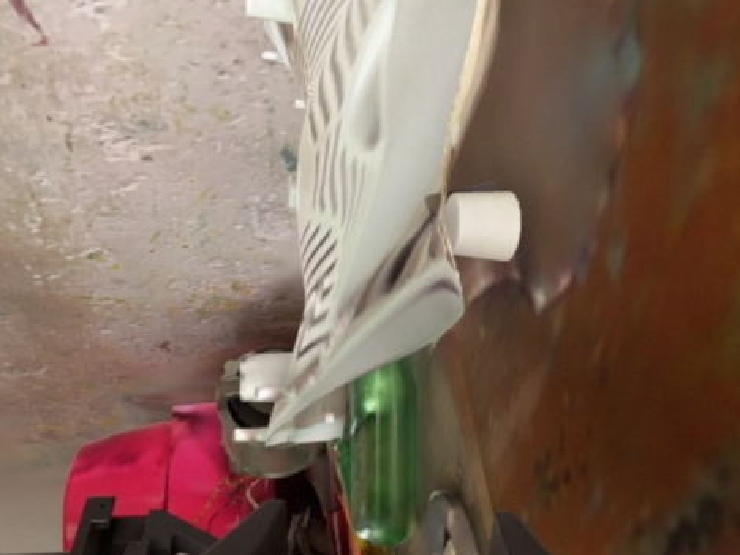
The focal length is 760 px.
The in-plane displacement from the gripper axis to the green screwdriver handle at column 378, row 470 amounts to 0.015 m to the left and 0.140 m down.
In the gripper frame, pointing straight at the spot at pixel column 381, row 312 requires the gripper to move down.
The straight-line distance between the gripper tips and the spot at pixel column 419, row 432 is 0.259 m.
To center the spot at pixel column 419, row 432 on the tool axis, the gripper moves 0.004 m to the right and 0.131 m down.
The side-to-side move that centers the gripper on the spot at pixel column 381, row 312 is 0.008 m to the left.
